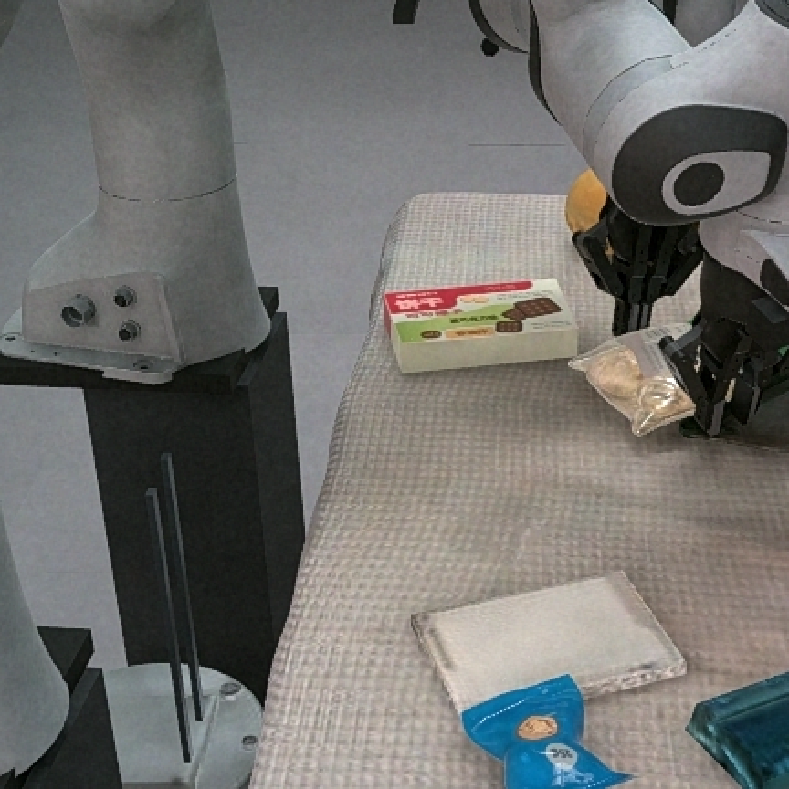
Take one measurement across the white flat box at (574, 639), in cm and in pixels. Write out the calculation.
True size ≈ 14.3 cm
Edge pixels: (434, 670), (658, 622)
Size in pixels = √((658 - 434)² + (670 - 622)²) = 229 px
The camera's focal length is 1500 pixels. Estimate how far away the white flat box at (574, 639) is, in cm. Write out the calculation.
Distance from the camera = focal length × true size / size in pixels = 1500 × 14.3 / 229 = 93.7 cm
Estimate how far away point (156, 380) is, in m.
1.20
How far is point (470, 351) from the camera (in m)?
1.24
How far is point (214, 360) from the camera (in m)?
1.23
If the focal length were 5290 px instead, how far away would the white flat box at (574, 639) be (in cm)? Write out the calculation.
Distance from the camera = focal length × true size / size in pixels = 5290 × 14.3 / 229 = 330.3 cm
